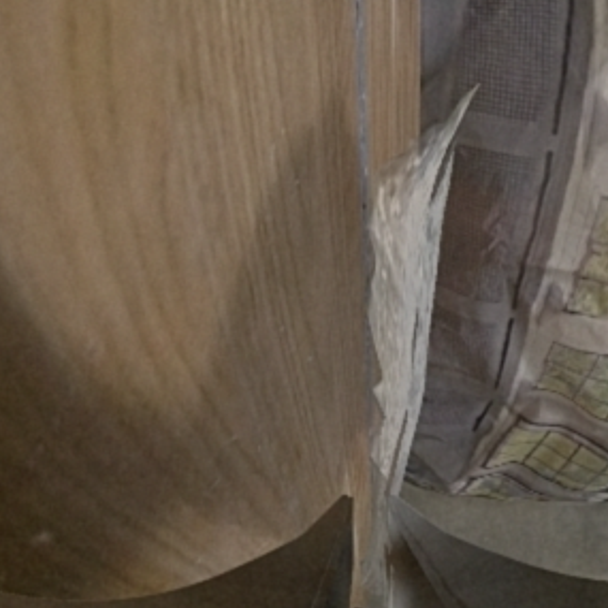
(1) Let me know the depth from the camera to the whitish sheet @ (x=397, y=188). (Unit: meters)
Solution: 0.124 meters or so.
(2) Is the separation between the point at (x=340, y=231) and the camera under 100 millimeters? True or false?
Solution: false
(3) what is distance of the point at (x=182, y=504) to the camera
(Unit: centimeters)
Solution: Maybe 10.7 centimeters.
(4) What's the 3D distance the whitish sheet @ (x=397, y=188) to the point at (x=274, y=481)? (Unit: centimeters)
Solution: Straight line: 12.7 centimeters.
